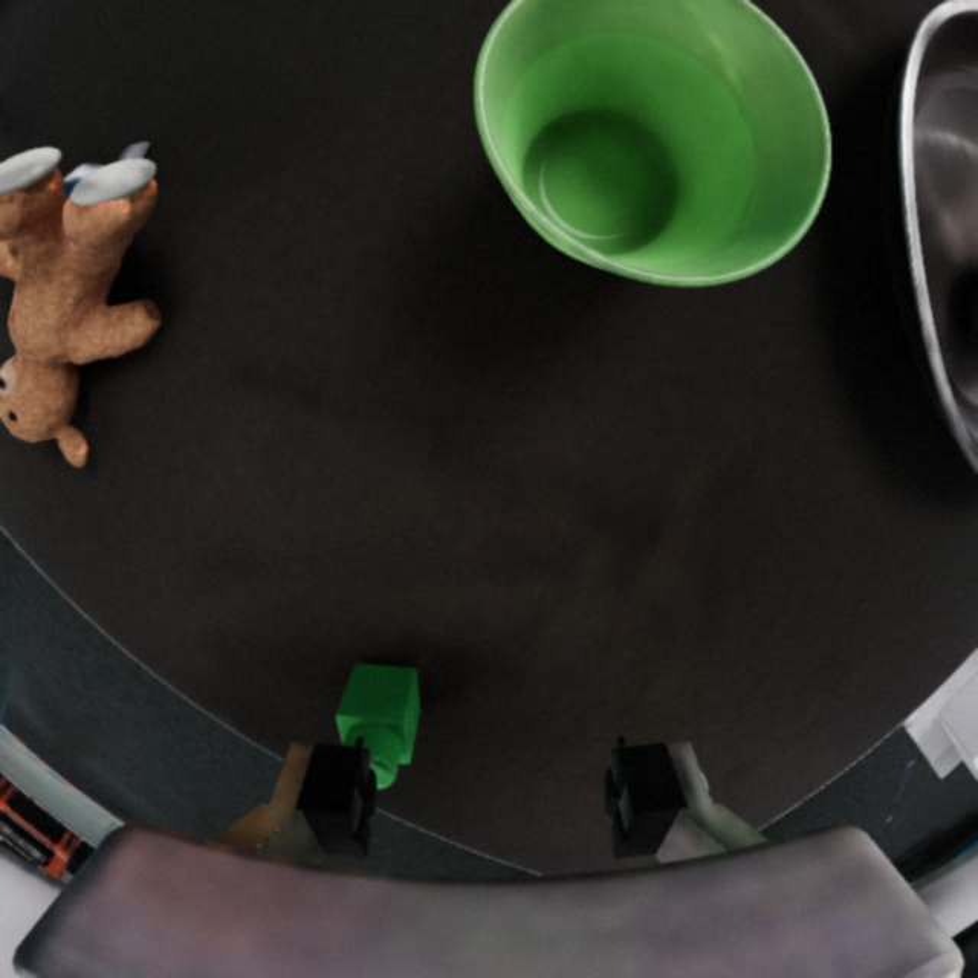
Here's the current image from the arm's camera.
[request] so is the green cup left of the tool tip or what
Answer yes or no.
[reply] No
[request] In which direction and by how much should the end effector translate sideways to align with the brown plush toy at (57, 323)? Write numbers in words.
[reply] Left by one hundred sixty-three millimetres
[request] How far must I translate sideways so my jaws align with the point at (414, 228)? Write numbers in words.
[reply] Left by twenty-six millimetres
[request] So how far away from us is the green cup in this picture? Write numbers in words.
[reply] One hundred thirty-five millimetres
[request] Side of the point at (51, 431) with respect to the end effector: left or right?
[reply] Left
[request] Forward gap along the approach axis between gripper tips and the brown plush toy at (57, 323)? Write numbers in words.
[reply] Eighty-eight millimetres
